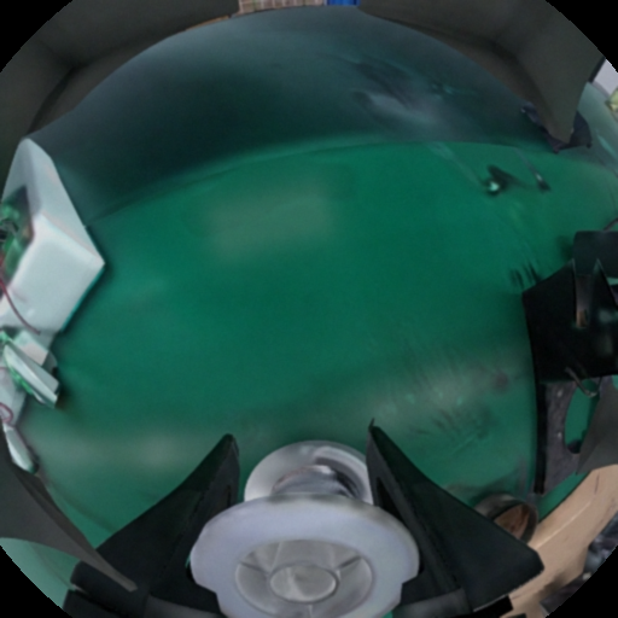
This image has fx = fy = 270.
Are the camera and point (338,566) separated by more than 1.1 inches? True or false? Answer: true
Which of the black stand at (576,351) or point (532,337) is the shorter distance from the camera? Answer: the black stand at (576,351)
Depth of point (581,349) from the viewer? Answer: approximately 3.7 inches
the depth at point (315,471)? Answer: approximately 3.9 inches
Give the 3D distance separating the black stand at (576,351) and point (410,509). Answer: approximately 5.5 inches
How far is point (46,242) from where the picture was taken? Answer: approximately 4.6 inches
Please determine how far apart point (315,471) and point (532,337) are. Answer: approximately 6.4 inches
